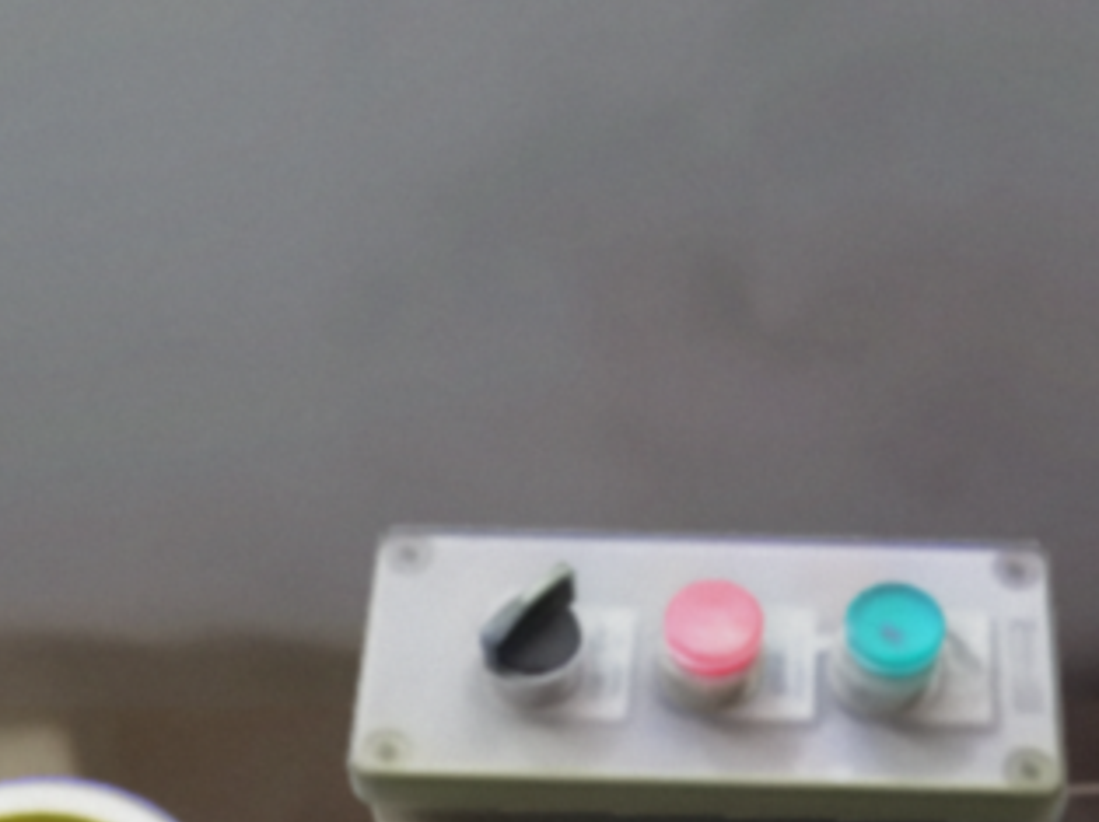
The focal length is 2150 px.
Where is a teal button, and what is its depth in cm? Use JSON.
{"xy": [915, 638], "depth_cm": 51.7}
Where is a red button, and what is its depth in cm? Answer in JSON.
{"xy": [712, 631], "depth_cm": 51.9}
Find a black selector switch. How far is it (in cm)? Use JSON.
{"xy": [530, 624], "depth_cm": 52.1}
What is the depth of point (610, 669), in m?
0.540
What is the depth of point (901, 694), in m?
0.522
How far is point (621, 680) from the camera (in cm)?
53.8
